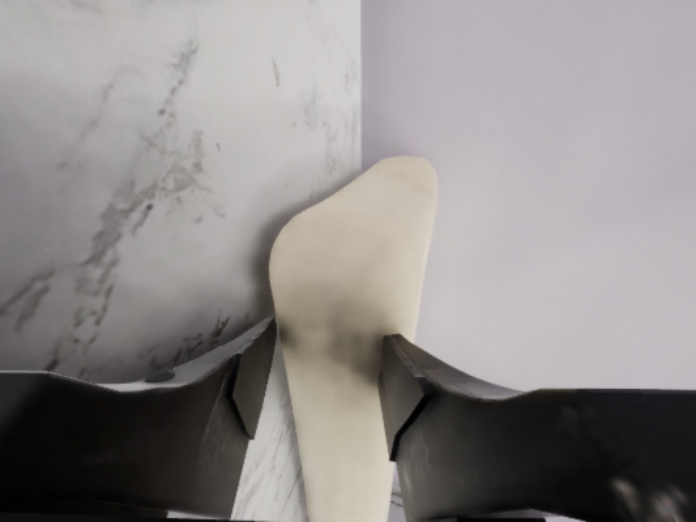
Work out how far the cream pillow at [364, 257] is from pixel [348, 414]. I get 9.3 cm.
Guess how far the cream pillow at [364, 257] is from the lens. About 10.5 cm from the camera.
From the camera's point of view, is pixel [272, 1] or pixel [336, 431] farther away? I'd go with pixel [336, 431].
